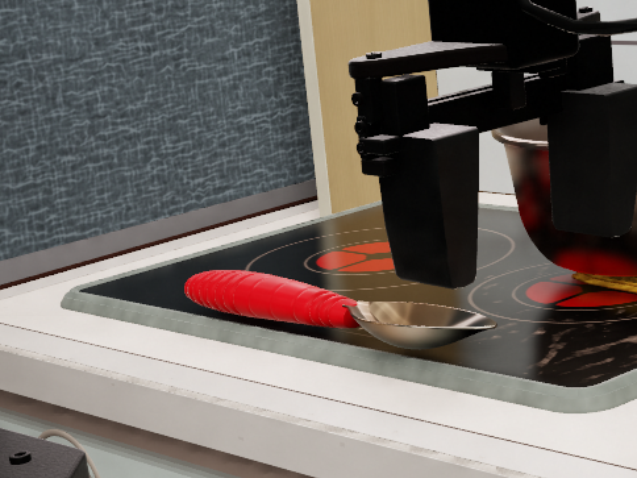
How far is point (387,173) from where the picture was taken in cm? A rough figure will do.
51 centimetres
distance from the spoon seen at (415,318) to point (586,215) in cm? A rough figure will do.
9 centimetres
From where the camera is, is point (24,397) the more distant one compared to point (586,215)? Write 1 for yes and 0 for no.
1
Hey, which is nearer the camera, the spoon seen at (415,318) or point (75,128)?
The spoon seen at (415,318)
how far point (565,78) from point (241,21)
Report lengths in cm. A rough figure will do.
35 centimetres
Need the camera-distance difference: point (241,21) minus point (565,78). Report lengths in cm. A rough figure will do.
33 centimetres
Can you tell how far point (266,302) is from the camera in cm? A rough figure will do.
66 centimetres
